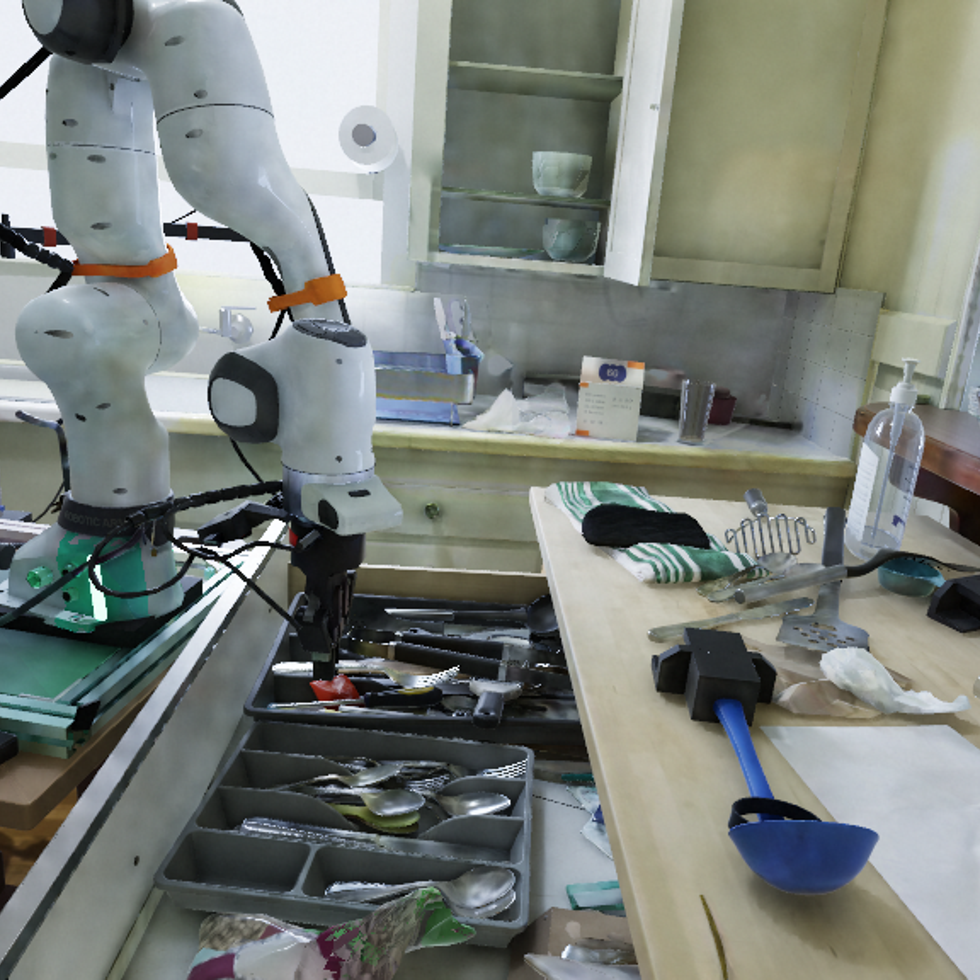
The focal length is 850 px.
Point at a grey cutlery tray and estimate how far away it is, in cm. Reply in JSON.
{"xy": [205, 843], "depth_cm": 75.0}
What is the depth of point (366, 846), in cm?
77.3
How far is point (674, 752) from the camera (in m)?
0.66
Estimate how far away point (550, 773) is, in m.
0.92
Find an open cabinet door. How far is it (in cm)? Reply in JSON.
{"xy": [638, 121], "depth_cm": 161.5}
